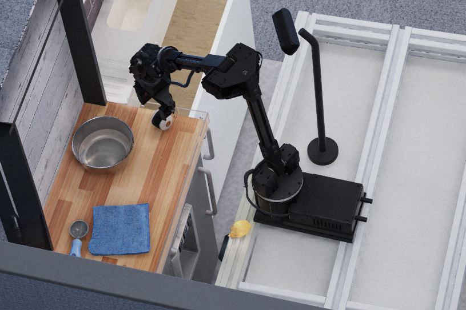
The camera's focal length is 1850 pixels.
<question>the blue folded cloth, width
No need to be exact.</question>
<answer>0.1m</answer>
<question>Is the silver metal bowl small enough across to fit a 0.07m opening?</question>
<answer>no</answer>
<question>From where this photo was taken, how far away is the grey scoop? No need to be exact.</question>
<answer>3.5m</answer>
